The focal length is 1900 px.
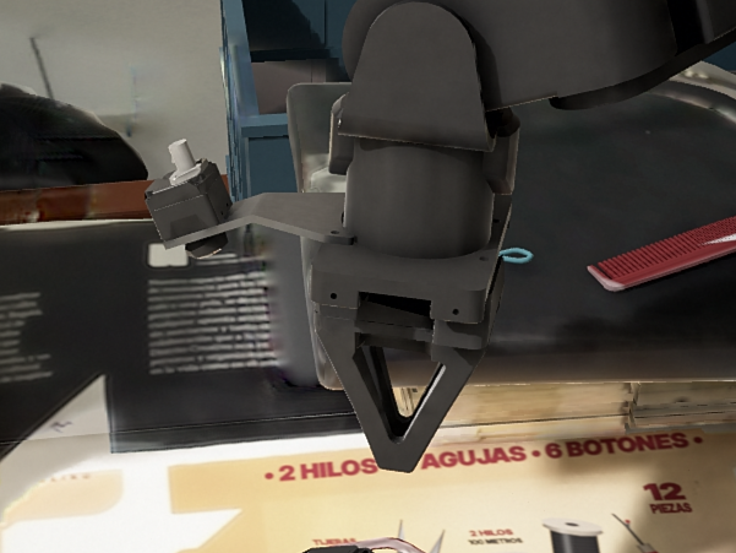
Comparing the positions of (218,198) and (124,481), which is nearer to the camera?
(218,198)

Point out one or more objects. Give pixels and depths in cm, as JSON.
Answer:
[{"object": "red comb", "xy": [666, 264], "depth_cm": 94.1}]

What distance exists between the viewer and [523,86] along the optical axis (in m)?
0.674

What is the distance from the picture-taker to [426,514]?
37.17 inches

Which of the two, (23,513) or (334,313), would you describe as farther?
(23,513)

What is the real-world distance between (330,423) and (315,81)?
3.990 feet

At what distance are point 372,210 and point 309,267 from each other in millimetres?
234

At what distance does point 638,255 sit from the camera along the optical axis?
946 millimetres

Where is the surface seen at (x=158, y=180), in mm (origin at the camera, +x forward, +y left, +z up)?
(747, 83, 38)

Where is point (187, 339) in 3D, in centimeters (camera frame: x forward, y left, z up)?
(104.2, 9.9, -3.4)

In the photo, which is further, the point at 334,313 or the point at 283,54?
the point at 283,54

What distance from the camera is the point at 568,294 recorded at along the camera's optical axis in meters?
0.923

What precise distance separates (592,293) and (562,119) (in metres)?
0.158

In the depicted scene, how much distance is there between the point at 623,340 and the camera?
902 millimetres

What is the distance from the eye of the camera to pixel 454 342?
0.701m

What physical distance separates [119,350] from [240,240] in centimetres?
10.5

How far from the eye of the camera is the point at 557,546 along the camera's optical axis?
928 millimetres

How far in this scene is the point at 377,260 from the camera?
703 mm
